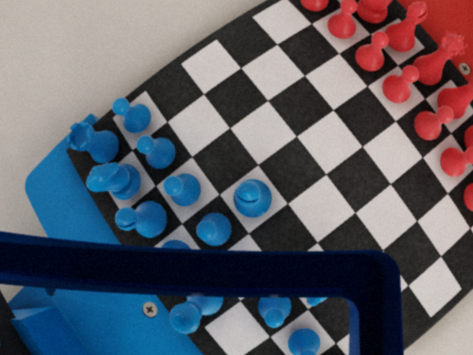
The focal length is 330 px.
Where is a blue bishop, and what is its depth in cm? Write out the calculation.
Location: (152, 215)
Edges: (140, 203), (140, 235)
Size in pixels = 235 - 203 = 32 px
Actual size ≈ 1.4 cm
Distance from the camera = focal length * actual size / size in pixels = 330 * 1.4 / 32 = 14.4 cm
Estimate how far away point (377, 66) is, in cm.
14.8
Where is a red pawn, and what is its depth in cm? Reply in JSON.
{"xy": [337, 27], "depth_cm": 14.5}
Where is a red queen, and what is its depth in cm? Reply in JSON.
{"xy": [426, 67], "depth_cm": 14.3}
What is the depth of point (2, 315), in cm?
11.1
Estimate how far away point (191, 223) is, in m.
0.145
